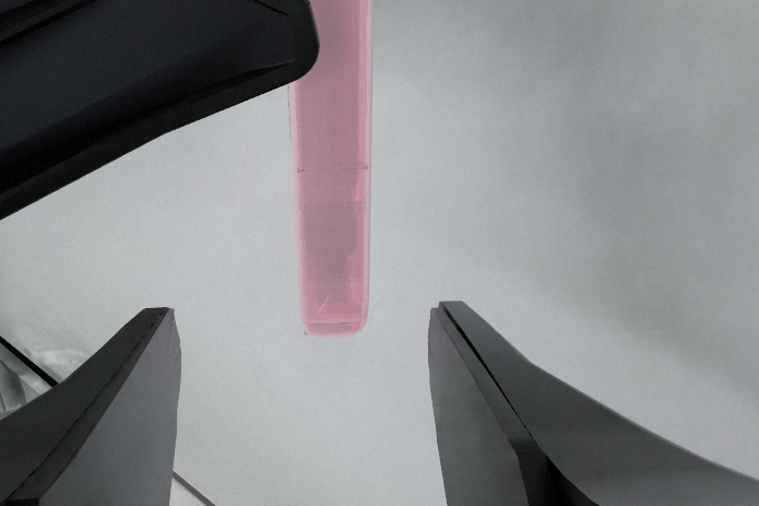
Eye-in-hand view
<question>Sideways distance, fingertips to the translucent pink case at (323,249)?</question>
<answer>Roughly 4mm right for the translucent pink case at (323,249).</answer>
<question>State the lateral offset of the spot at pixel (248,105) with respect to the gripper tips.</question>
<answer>It comes to 25mm left.</answer>
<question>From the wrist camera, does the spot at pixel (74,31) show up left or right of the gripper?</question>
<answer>The answer is left.</answer>
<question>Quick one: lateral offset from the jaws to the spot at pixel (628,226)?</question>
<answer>Something like 99mm right.</answer>
